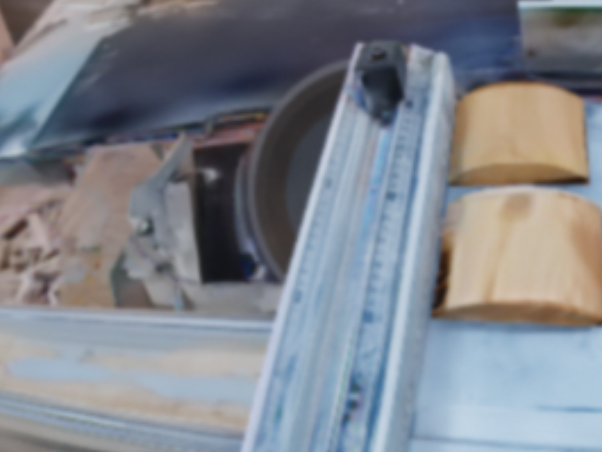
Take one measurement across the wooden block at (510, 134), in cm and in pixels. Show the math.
Physical size ≈ 11.8 cm
Opposite edges: (454, 134), (586, 134)
Size in the image = 586 − 454 = 132 px
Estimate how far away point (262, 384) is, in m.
0.373
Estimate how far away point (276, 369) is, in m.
0.381
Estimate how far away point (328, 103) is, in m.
0.611
